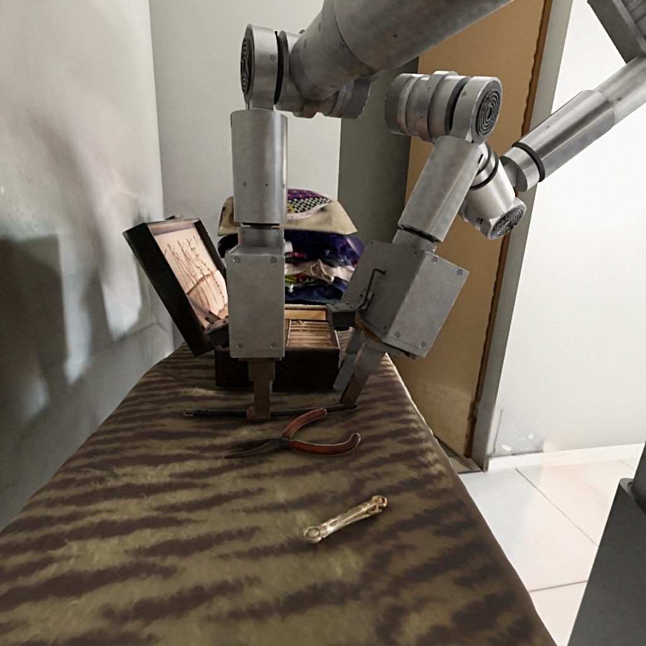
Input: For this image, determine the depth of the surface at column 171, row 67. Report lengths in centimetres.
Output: 97.7cm.
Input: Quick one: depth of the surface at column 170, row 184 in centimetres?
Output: 105.4cm.
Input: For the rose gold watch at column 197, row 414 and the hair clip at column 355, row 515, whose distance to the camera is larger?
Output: The rose gold watch.
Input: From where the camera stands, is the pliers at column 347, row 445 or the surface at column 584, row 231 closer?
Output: The pliers at column 347, row 445.
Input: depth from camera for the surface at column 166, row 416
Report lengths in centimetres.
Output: 38.1cm.
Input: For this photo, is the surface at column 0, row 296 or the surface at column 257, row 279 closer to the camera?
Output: The surface at column 257, row 279.
